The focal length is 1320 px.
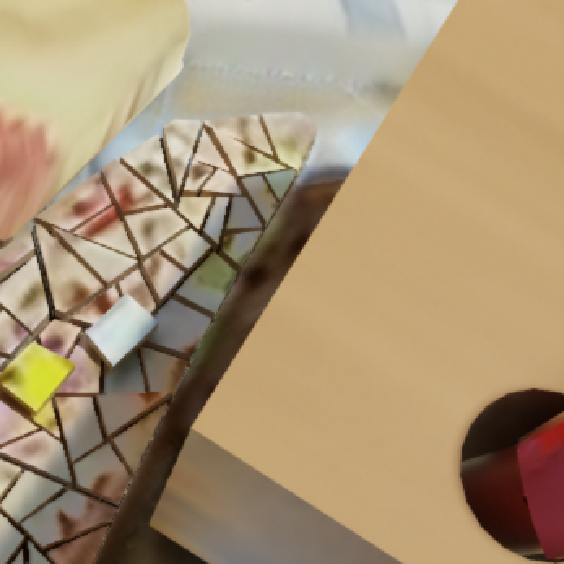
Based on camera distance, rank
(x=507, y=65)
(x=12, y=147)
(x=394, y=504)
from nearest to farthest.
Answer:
(x=394, y=504), (x=507, y=65), (x=12, y=147)

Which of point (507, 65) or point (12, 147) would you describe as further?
point (12, 147)

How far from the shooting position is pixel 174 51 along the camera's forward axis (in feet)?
0.766

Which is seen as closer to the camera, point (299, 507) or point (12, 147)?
point (299, 507)

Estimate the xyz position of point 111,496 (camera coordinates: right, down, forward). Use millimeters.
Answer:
(-28, 35, 216)

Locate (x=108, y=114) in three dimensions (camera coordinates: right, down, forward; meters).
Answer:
(-0.030, -0.029, 0.227)

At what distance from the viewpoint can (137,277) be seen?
0.231 meters

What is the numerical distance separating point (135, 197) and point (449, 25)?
0.272 feet

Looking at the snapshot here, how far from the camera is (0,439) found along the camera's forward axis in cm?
21.7

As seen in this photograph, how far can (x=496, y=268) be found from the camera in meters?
0.157

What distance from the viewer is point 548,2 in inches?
6.76

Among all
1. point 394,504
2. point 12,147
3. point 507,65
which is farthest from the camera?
point 12,147

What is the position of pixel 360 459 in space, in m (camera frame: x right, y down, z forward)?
(0.009, 0.020, 0.146)

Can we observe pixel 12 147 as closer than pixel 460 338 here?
No

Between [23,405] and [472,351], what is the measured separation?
94 mm

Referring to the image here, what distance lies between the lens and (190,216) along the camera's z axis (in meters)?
0.236

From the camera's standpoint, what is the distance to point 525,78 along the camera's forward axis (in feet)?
0.549

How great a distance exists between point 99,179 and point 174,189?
14 millimetres

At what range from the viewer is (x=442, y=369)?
0.498ft

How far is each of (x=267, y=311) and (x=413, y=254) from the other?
1.9cm

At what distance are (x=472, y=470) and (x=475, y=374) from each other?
1.7 cm

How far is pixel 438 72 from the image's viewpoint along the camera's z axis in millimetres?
165

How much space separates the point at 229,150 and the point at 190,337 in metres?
0.036
